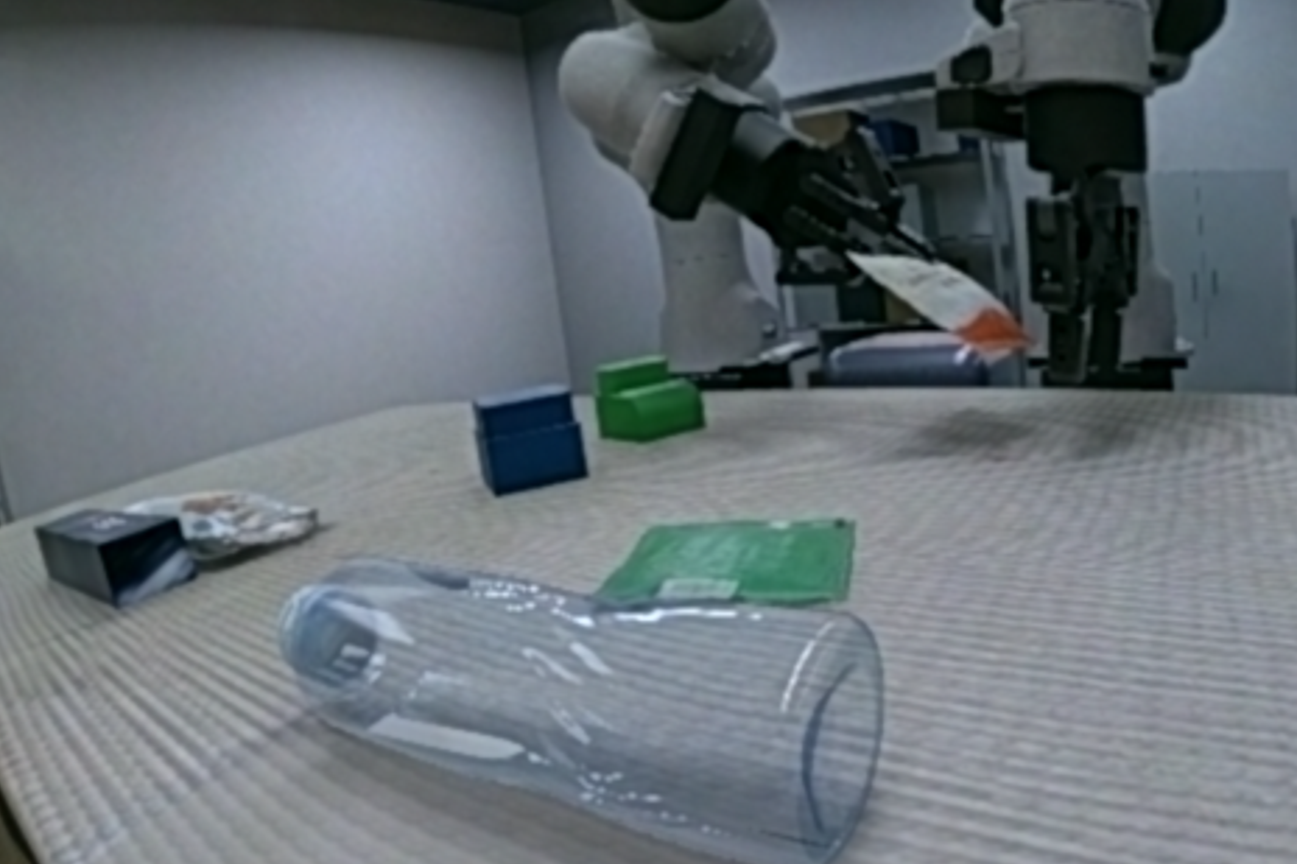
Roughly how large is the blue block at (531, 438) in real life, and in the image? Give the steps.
Real span ≈ 6.7 cm
Endpoints: (478, 449), (581, 429)
Apparent span = sqrt((581 - 478)^2 + (449 - 429)^2) = 105 px
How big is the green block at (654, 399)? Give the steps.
Real span ≈ 8.4 cm
Endpoints: (595, 408), (698, 393)
Apparent span = sqrt((698 - 595)^2 + (408 - 393)^2) = 104 px
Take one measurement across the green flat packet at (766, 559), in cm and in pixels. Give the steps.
Real span ≈ 9.6 cm
Endpoints: (626, 559), (852, 559)
Apparent span = 852 - 626 = 226 px
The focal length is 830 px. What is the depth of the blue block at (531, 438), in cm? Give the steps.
Distance from the camera = focal length * real span / apparent span = 830 * 6.7 / 105 = 53.0 cm
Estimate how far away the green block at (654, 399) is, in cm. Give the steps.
Distance from the camera = focal length * real span / apparent span = 830 * 8.4 / 104 = 67.0 cm
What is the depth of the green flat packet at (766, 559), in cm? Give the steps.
Distance from the camera = focal length * real span / apparent span = 830 * 9.6 / 226 = 35.3 cm
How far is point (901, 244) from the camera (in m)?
0.500
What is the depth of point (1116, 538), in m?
0.303
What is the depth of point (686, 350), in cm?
101.7
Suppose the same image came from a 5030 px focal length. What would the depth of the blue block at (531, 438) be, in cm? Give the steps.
Distance from the camera = focal length * real span / apparent span = 5030 * 6.7 / 105 = 321.0 cm
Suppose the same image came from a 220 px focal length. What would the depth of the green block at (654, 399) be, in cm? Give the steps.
Distance from the camera = focal length * real span / apparent span = 220 * 8.4 / 104 = 17.8 cm
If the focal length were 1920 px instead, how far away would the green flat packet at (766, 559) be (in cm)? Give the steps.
Distance from the camera = focal length * real span / apparent span = 1920 * 9.6 / 226 = 81.6 cm
